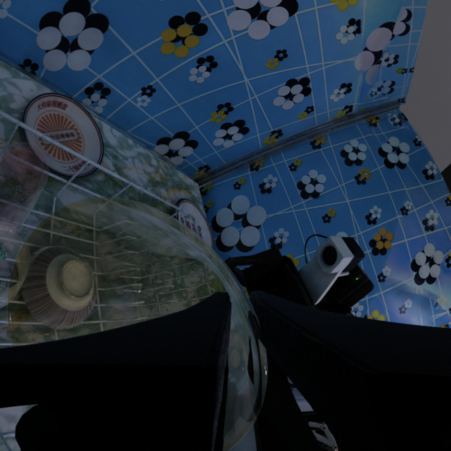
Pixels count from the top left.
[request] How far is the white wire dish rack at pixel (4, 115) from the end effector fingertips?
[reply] Approx. 28.4 centimeters.
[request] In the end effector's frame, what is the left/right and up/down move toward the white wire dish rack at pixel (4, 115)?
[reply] Left 23.6 centimeters, up 12.7 centimeters.
